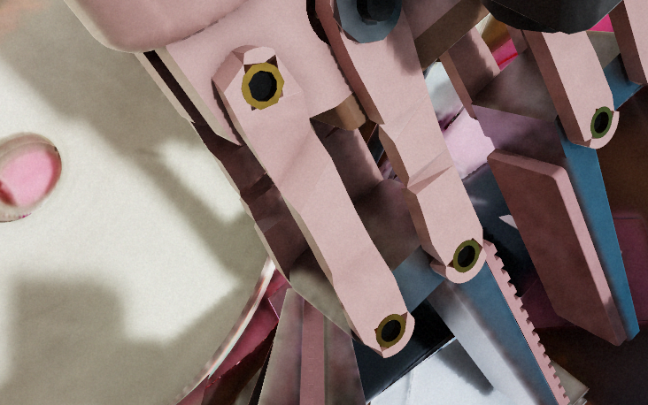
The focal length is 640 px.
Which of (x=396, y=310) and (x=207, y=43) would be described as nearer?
(x=207, y=43)

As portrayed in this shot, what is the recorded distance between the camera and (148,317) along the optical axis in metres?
0.179

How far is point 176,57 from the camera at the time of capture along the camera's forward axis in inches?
3.16

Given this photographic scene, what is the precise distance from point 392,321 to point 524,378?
47 millimetres

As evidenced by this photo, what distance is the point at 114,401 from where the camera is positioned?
6.76 inches

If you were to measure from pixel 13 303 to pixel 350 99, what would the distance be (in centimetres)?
13.6

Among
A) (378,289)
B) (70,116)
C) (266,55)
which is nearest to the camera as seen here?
(266,55)

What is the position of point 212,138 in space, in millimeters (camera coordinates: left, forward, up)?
(19, 112, 11)

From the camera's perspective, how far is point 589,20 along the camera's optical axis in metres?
0.064

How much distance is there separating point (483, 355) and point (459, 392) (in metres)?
0.034

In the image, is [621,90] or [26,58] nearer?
[621,90]

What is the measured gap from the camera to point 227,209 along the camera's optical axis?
0.620 feet

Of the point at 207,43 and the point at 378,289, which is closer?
the point at 207,43

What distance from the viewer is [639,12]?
116 millimetres

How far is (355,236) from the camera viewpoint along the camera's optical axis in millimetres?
97

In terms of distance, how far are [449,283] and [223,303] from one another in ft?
0.261

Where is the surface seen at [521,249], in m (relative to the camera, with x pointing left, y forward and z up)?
(-0.057, 0.185, -0.014)

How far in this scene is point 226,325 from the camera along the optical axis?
177 mm

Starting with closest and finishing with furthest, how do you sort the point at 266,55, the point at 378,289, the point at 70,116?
the point at 266,55 < the point at 378,289 < the point at 70,116

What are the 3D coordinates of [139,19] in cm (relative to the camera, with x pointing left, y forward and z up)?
(2.1, 7.5, 2.1)

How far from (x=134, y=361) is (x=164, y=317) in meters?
0.014

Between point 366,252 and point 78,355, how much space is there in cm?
11.3

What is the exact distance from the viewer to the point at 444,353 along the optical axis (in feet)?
0.587
